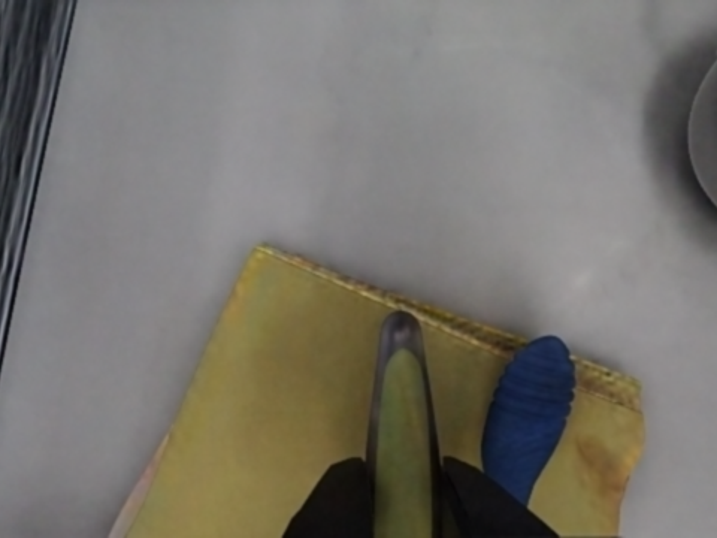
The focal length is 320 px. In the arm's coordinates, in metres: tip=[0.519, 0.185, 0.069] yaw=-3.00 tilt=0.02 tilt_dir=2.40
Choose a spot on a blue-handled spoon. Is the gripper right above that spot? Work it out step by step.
Blue-handled spoon: pixel (534, 371)
Spot straight below the gripper: (392, 456)
Error right in the picture ≈ 0.040 m
Error up in the picture ≈ 0.033 m
Picture right, in the arm's axes = (cos(yaw), sin(yaw)) = (cos(-3.00), sin(-3.00)) = (-0.990, -0.141)
Picture up, in the arm's axes = (-sin(yaw), cos(yaw)) = (0.141, -0.990)
Move = error right * picture right + error up * picture up = 0.040 * (-0.990, -0.141) + 0.033 * (0.141, -0.990) = (-0.035, -0.038) m
New position = tip + move = (0.519, 0.185) + (-0.035, -0.038) = (0.484, 0.147) m
Length of the move = sqrt((-0.035)^2 + (-0.038)^2) = 0.052 m
Lined up (within 0.02 m)? 0.052 >= 0.02, so no
